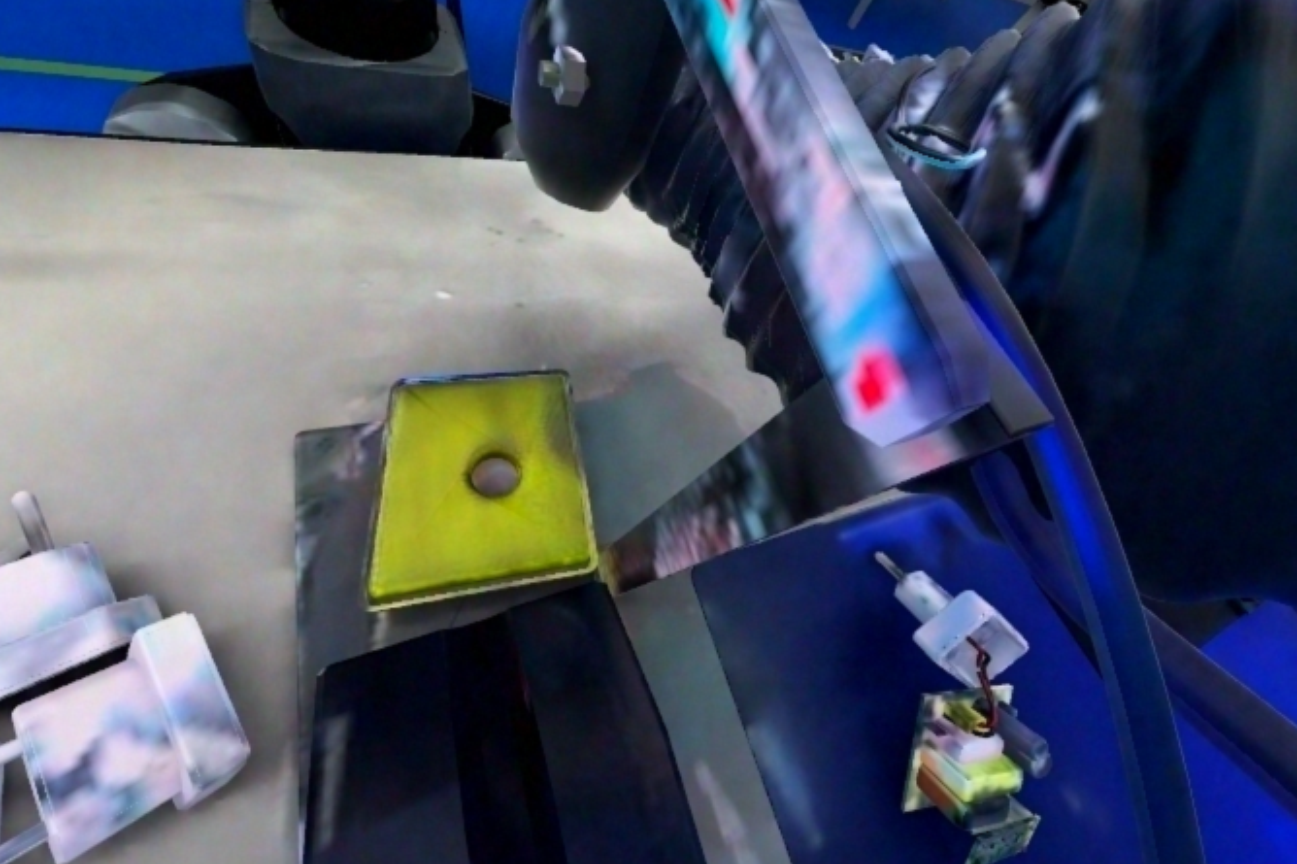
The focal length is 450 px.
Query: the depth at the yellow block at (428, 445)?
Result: About 0.150 metres.
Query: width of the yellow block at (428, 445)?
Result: 0.062 metres
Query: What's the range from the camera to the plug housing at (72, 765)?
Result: Close to 0.098 metres.
